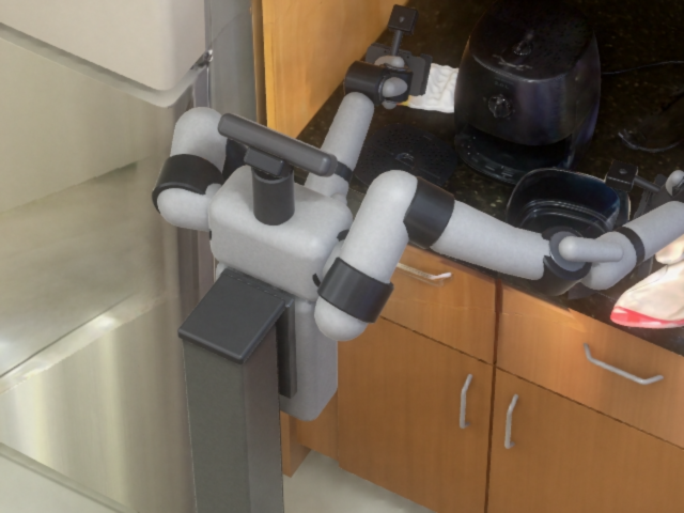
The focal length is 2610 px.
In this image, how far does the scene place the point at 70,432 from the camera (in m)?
4.92

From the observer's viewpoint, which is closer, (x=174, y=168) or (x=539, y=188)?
(x=174, y=168)

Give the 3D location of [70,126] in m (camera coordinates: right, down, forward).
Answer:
(-0.447, -0.213, 4.295)

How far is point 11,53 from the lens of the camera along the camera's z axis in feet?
13.95

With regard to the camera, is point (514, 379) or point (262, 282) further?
point (514, 379)

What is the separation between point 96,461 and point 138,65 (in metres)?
1.09

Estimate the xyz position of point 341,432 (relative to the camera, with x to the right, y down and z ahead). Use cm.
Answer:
(-0.1, 33.0, 490.0)

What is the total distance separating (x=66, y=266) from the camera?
4565 mm

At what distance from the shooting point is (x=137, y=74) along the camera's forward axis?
4.11m

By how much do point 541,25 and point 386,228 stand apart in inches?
27.73

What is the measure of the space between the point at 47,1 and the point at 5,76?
9.14 inches

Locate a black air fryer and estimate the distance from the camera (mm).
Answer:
(518, 49), 4190 mm

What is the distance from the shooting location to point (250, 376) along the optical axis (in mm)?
3773

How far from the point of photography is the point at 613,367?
14.088ft

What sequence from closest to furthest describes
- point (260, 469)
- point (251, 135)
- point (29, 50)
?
1. point (251, 135)
2. point (260, 469)
3. point (29, 50)

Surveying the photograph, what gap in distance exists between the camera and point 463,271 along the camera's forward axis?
4368mm

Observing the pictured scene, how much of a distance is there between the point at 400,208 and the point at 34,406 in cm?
145.6

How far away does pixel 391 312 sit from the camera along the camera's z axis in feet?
14.94
